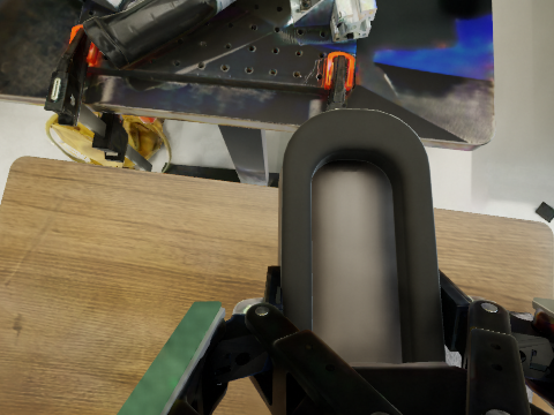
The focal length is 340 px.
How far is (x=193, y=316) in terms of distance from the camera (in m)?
0.109

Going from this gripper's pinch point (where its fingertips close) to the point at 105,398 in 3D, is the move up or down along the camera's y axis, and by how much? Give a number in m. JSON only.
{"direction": "down", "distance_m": 0.162}

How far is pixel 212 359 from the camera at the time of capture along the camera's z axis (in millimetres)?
111

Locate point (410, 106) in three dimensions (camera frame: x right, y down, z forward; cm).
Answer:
(14.5, -10.9, 36.8)

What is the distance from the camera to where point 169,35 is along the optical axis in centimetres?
32.8

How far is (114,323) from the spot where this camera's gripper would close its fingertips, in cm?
29.9

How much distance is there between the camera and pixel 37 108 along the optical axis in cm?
115.7

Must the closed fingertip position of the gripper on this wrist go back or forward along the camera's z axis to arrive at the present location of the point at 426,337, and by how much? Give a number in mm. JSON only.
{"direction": "back", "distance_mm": 38}

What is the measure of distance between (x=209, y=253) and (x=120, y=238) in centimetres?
10.0

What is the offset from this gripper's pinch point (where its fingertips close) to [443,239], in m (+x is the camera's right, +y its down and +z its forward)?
(0.155, 0.001, 0.214)

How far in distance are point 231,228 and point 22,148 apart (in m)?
1.103

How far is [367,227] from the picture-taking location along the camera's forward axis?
6.43 inches

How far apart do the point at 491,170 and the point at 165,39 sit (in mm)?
1158

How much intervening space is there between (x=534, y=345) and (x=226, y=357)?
0.101 meters

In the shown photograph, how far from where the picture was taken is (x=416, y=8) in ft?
1.284

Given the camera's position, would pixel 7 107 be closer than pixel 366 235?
No

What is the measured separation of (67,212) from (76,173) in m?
0.046

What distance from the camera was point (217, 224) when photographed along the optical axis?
38.6cm

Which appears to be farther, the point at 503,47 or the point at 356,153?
the point at 503,47

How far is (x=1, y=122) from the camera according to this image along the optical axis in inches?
45.17

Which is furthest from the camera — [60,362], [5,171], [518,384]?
[5,171]

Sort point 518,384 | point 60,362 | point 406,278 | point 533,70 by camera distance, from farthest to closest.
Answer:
point 533,70 → point 60,362 → point 406,278 → point 518,384

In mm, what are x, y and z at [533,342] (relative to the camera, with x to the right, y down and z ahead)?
(84, 44, 110)

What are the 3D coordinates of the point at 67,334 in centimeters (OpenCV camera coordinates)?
(-22.1, 13.5, 36.6)

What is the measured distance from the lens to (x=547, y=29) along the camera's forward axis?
1231mm

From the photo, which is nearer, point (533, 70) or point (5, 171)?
point (5, 171)

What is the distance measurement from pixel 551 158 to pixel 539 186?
0.110 m
